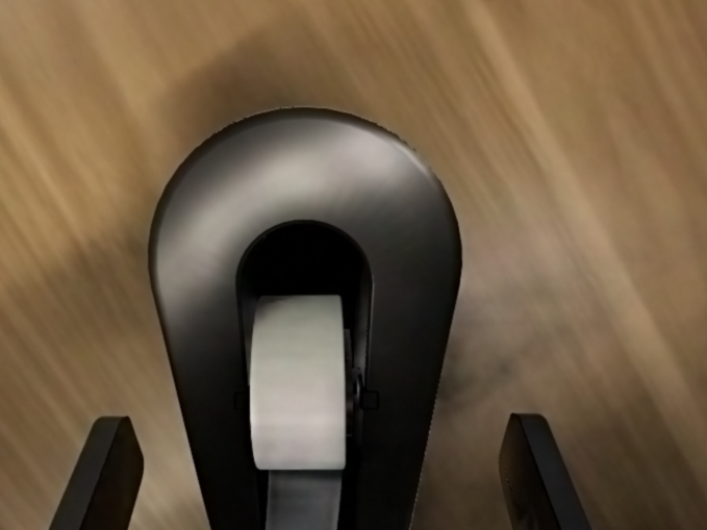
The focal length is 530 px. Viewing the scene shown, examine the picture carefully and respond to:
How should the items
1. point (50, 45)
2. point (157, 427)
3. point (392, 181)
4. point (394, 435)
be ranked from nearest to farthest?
point (392, 181) < point (394, 435) < point (50, 45) < point (157, 427)

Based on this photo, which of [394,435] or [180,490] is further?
[180,490]

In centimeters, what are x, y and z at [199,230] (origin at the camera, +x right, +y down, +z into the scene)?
(-3.0, -0.7, 10.1)

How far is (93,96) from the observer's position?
0.16 metres

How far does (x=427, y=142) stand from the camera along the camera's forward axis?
0.17m

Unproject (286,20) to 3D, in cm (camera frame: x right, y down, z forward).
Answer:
(-2.0, -7.4, 15.6)

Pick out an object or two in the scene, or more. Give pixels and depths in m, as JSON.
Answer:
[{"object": "black tape dispenser", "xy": [287, 415], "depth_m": 0.108}]

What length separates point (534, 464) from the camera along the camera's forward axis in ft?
0.35

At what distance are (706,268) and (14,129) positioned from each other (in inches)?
8.86

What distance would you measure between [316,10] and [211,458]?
5.04 inches

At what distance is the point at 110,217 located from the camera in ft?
0.54

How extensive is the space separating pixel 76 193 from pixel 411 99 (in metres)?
0.11

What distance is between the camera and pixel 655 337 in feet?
0.60

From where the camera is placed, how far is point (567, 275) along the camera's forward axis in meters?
0.18

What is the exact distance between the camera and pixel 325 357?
110mm

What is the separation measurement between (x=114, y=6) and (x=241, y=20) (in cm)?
3.8

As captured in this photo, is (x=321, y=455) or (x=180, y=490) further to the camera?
(x=180, y=490)

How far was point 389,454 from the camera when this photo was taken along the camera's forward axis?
4.91 inches
